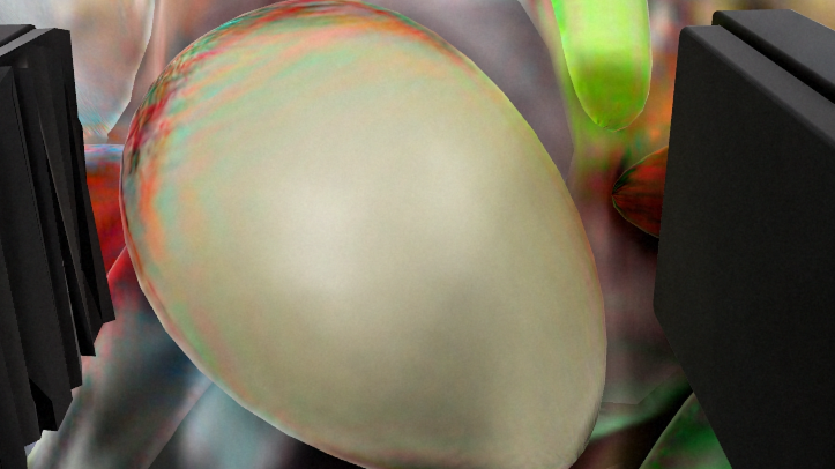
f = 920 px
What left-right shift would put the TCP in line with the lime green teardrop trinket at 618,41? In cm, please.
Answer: Right 2.6 cm.
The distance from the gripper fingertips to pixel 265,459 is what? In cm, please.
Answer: Roughly 4.3 cm.
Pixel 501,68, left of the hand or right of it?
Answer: Right.
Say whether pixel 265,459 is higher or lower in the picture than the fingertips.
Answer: Lower.
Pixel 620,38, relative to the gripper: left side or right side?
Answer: Right.
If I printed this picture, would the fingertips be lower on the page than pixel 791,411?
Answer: Nope.
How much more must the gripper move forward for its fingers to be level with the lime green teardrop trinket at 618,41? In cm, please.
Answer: Roughly 2.3 cm.
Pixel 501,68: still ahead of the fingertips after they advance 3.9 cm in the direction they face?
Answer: Nope.
